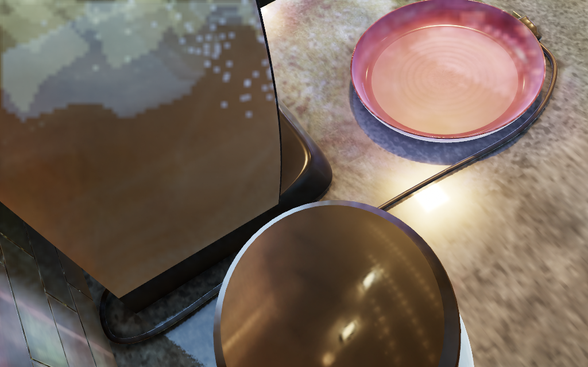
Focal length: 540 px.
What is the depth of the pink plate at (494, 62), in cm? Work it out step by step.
Physical span ≈ 19.0 cm
Edges: (350, 71), (545, 71)
Apparent span = 545 - 350 = 195 px
Depth = focal length · physical span / apparent span = 540 · 19.0 / 195 = 52.6 cm
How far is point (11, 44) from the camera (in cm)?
24.7
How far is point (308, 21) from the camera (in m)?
0.64
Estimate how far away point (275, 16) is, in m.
0.65
